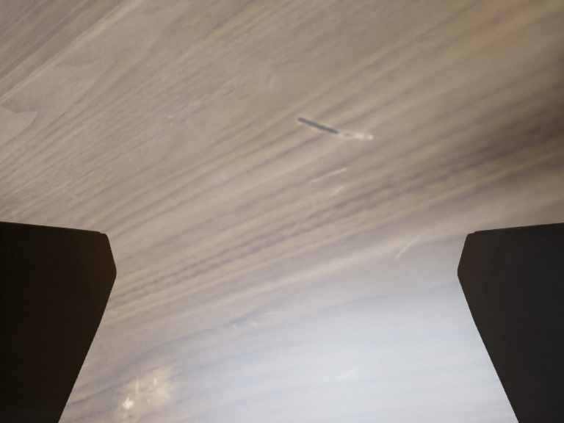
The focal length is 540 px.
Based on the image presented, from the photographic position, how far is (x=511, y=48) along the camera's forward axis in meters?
0.202

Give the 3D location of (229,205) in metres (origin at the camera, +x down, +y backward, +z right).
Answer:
(-0.003, -0.263, -0.026)

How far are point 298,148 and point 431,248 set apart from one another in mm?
75

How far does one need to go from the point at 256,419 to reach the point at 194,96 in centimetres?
16.2

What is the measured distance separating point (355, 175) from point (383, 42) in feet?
0.188

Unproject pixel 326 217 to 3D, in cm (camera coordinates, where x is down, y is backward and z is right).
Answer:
(0.3, -23.7, 2.0)

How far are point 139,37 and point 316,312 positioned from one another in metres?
0.182

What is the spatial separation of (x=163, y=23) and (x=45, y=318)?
24.1cm

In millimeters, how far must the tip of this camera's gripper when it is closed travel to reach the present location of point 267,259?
137

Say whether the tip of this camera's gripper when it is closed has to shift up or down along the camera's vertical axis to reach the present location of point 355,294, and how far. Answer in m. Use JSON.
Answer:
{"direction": "down", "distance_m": 0.026}

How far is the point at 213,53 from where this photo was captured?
274mm

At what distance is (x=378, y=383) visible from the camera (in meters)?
0.221

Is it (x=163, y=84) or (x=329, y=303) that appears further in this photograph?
(x=163, y=84)

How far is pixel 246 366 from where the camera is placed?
253 millimetres

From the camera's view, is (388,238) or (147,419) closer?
(388,238)

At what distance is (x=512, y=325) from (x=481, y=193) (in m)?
0.122

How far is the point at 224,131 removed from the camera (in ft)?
0.878

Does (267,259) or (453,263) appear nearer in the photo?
(453,263)

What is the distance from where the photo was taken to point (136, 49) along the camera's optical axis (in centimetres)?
30.2

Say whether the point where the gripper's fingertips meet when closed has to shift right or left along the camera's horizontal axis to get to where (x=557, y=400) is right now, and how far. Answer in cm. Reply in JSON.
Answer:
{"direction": "right", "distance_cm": 3.9}

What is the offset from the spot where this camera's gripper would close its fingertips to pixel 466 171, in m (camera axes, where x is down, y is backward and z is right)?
(-0.024, -0.093, 0.070)

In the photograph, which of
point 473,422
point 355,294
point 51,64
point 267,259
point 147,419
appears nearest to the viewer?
point 473,422

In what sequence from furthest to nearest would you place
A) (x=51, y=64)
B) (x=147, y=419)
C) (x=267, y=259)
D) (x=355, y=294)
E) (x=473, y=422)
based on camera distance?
(x=51, y=64)
(x=147, y=419)
(x=267, y=259)
(x=355, y=294)
(x=473, y=422)

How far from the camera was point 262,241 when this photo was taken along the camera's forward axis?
25.3 centimetres

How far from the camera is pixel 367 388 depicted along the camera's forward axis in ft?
0.731

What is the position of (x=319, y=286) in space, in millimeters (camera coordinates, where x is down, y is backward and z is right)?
(33, -236, 17)

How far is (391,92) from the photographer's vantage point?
0.738ft
